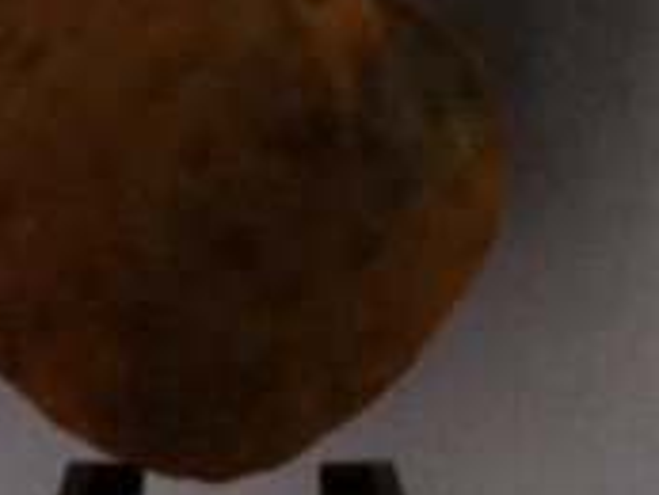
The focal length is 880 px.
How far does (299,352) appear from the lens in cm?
13.6

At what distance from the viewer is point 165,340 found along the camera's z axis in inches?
5.12

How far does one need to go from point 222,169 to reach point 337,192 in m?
0.017

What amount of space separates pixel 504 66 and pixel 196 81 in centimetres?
10.8

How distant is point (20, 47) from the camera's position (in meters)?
0.132

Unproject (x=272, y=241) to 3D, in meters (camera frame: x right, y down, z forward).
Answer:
(-0.009, -0.001, 0.128)

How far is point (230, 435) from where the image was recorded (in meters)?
0.141

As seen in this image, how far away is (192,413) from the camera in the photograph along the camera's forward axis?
137 millimetres

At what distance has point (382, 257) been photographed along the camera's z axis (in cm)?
13.6

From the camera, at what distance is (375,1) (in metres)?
0.142

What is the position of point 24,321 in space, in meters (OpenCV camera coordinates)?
(-0.048, 0.011, 0.135)

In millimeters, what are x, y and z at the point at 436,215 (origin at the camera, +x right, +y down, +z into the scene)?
(16, -6, 142)

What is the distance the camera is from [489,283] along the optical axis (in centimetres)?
23.0

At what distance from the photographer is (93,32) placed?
12.5 centimetres
